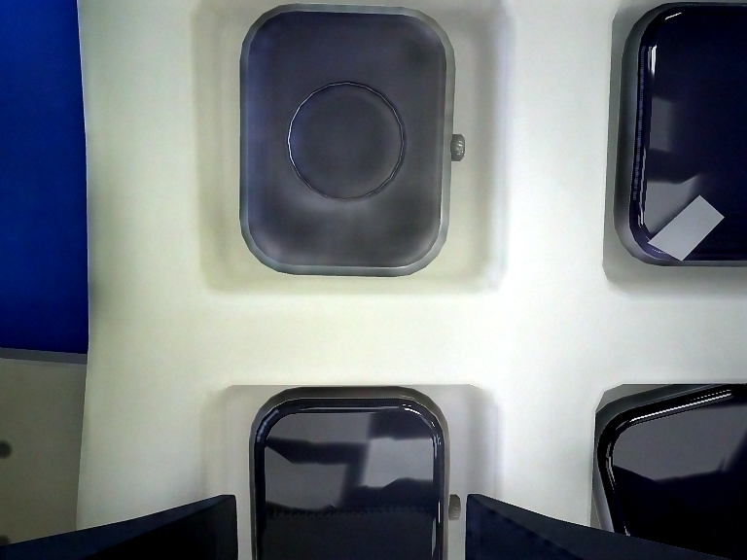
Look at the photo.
tool tip to the point at x=541, y=168 along axis - 6 mm
sideways move to the point at x=73, y=22 - 71 mm to the left
the point at x=486, y=411 lateral side vs the fingertips - right
fingers to the point at x=73, y=22 forward along the tool axis - 55 mm
lateral correction for the point at x=541, y=168 - right
TCP approach distance the point at x=486, y=411 - 12 mm
